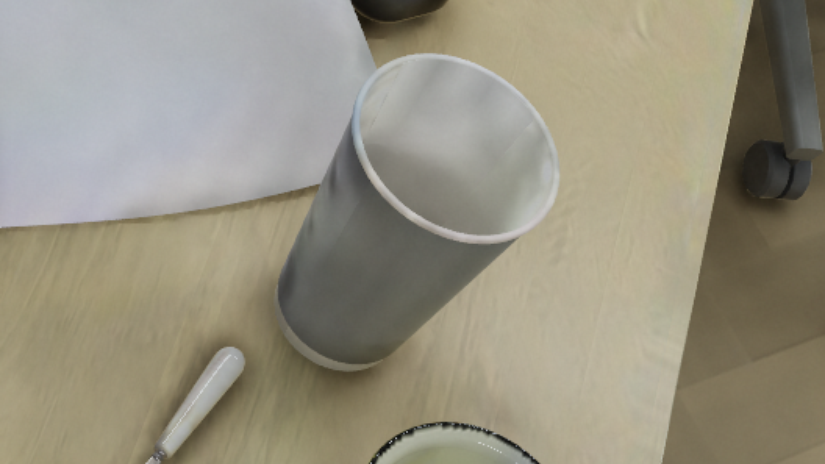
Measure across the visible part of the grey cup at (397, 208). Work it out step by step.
True size: about 8.0 cm
Endpoints: (339, 142), (465, 285)
Apparent size = sqrt((465 - 339)^2 + (285 - 142)^2) = 191 px
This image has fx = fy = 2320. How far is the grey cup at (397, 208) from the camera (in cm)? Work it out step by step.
Distance from the camera = focal length * true size / apparent size = 2320 * 8.0 / 191 = 97.2 cm
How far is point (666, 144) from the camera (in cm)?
118.3
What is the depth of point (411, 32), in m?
1.15
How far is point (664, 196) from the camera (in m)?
1.16
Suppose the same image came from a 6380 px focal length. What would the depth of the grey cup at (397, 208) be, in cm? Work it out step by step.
Distance from the camera = focal length * true size / apparent size = 6380 * 8.0 / 191 = 267.2 cm
